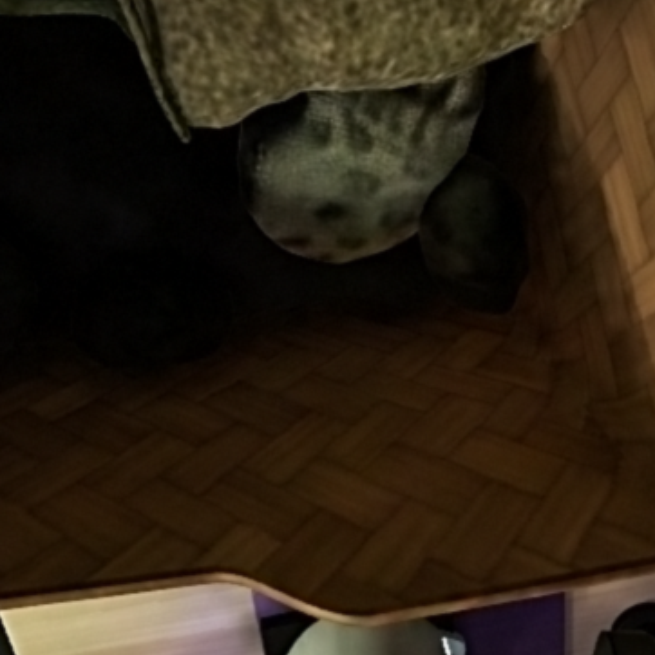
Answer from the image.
- Which has the larger depth value, pixel x=13, y=476 or pixel x=134, y=549?
(a) pixel x=13, y=476
(b) pixel x=134, y=549
- (a) pixel x=13, y=476
- Which has the larger depth value, pixel x=393, y=279 or pixel x=313, y=208?
(a) pixel x=313, y=208
(b) pixel x=393, y=279
- (b) pixel x=393, y=279
- Which has the larger depth value, pixel x=143, y=560 or pixel x=596, y=592?
(a) pixel x=596, y=592
(b) pixel x=143, y=560
- (a) pixel x=596, y=592
- What's the length of the vector from pixel x=105, y=560 to pixel x=134, y=549?
- 0.7 centimeters
- Depth reading at pixel x=105, y=560?
(a) 18.2 centimeters
(b) 9.3 centimeters
(c) 70.4 centimeters
(d) 35.8 centimeters
- (a) 18.2 centimeters
